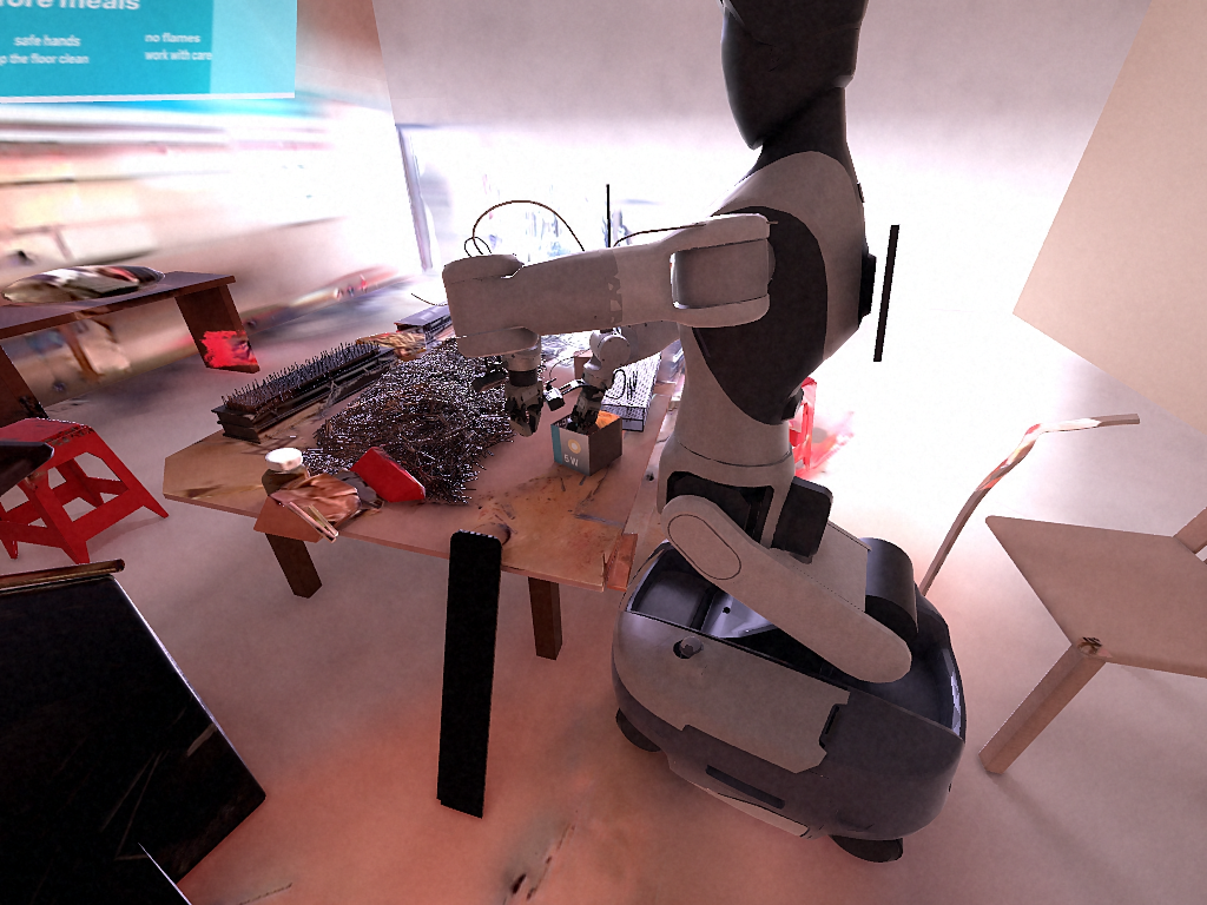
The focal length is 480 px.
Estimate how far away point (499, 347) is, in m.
0.562
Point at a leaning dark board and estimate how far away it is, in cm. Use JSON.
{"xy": [469, 732], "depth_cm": 101.6}
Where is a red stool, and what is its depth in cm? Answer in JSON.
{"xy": [80, 440], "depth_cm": 163.2}
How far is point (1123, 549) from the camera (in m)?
1.153
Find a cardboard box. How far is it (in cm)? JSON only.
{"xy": [599, 436], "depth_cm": 119.5}
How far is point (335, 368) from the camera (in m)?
1.541
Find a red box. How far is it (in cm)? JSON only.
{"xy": [378, 479], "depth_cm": 115.4}
